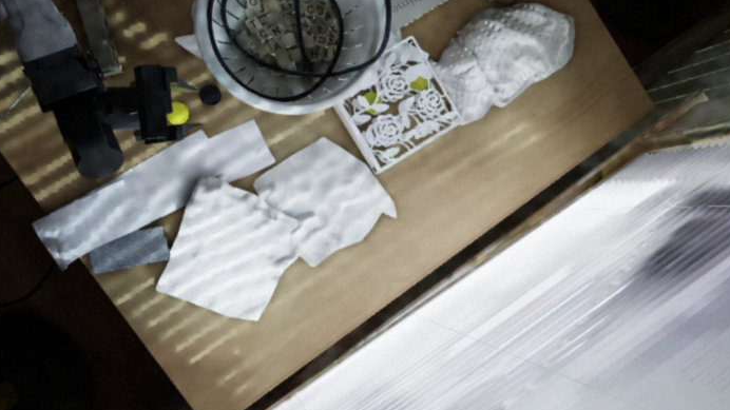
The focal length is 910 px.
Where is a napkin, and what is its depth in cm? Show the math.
Position in the image: (329, 183)
Edges: (295, 153), (355, 243)
Apparent span = sqrt((355 - 295)^2 + (243 - 153)^2) = 108 px
Physical span: about 16.6 cm
Distance = focal length * physical span / apparent span = 910 * 16.6 / 108 = 139.9 cm
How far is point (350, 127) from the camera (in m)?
1.384
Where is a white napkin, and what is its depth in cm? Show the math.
Position in the image: (241, 246)
Edges: (213, 310), (256, 195)
Apparent span = sqrt((256 - 213)^2 + (310 - 195)^2) = 123 px
Physical span: about 18.4 cm
Distance = focal length * physical span / apparent span = 910 * 18.4 / 123 = 136.1 cm
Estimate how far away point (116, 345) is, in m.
2.017
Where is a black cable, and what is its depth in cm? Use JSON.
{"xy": [304, 62], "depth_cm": 136.5}
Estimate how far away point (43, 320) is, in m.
1.965
